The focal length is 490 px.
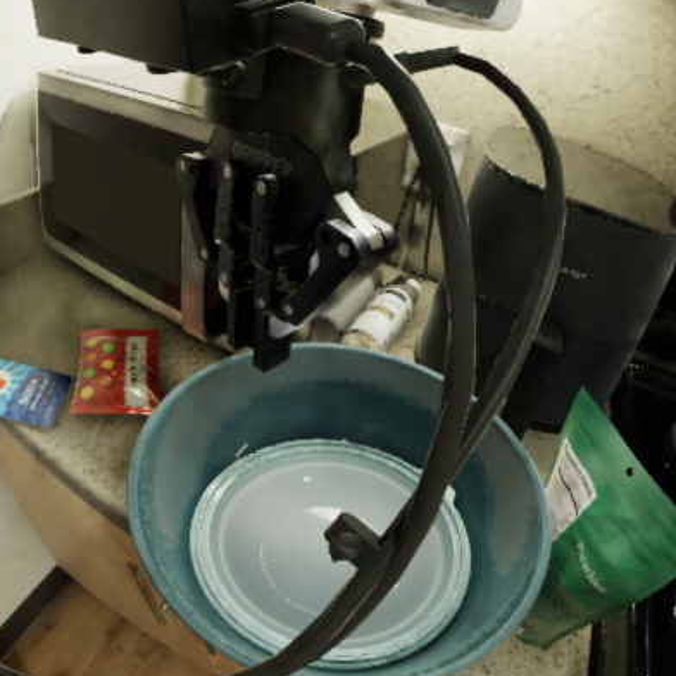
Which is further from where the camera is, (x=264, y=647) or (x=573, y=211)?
(x=573, y=211)

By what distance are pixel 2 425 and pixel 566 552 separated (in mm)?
551

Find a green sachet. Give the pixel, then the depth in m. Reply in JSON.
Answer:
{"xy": [595, 497], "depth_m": 0.300}

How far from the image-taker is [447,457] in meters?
0.084

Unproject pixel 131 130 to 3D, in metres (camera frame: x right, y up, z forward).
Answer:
(-0.231, 0.209, 0.462)

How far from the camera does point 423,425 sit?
44.6 cm

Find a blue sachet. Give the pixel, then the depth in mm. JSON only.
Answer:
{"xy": [30, 388], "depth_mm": 471}

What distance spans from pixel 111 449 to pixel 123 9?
1.463 ft

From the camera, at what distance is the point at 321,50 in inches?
2.93

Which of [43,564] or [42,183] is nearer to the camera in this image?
[42,183]

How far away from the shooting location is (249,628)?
0.295 meters

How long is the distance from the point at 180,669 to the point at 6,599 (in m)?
0.425

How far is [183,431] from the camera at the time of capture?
0.380 meters

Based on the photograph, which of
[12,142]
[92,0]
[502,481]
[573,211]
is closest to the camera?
[92,0]

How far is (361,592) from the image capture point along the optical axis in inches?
3.50

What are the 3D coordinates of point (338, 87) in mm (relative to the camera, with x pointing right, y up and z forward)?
(-2, 94, 167)

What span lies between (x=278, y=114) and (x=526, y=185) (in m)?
0.330

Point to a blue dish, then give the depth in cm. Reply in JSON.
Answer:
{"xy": [178, 438], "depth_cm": 37.4}

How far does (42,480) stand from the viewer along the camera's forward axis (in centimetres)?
59.1

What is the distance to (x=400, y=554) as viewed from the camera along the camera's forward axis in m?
0.089
